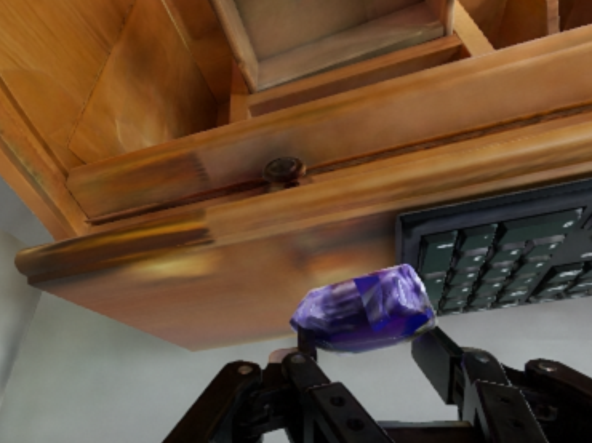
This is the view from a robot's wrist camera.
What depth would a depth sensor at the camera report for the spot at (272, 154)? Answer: about 20.7 centimetres
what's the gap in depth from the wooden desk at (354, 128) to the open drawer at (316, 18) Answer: about 13.9 centimetres
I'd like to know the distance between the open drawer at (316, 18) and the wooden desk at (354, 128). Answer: about 20.3 centimetres
